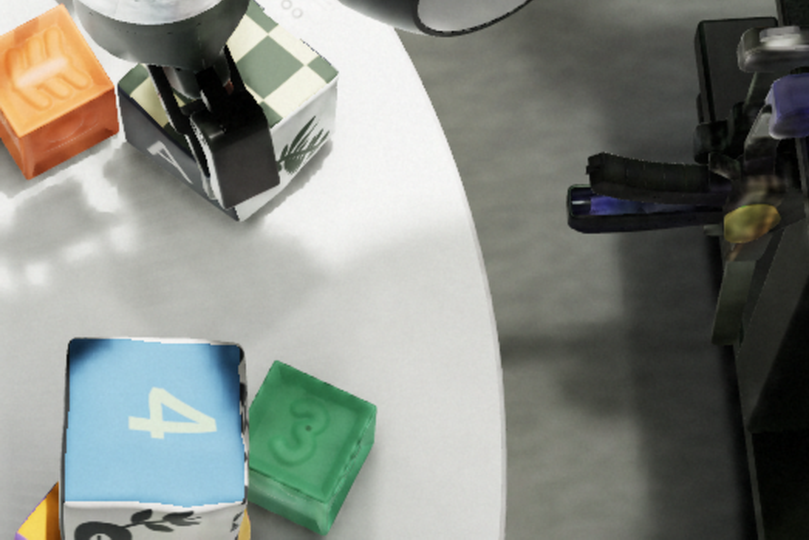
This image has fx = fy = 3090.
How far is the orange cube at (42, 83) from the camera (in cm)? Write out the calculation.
True size ≈ 7.4 cm
Opposite edges: (13, 29), (79, 153)
Size in the image = √((79 - 13)² + (153 - 29)²) = 140 px
Distance = focal length × true size / size in the image = 3090 × 7.4 / 140 = 163.3 cm
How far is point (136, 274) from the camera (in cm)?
153.2
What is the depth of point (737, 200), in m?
1.529
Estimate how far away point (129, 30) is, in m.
1.238
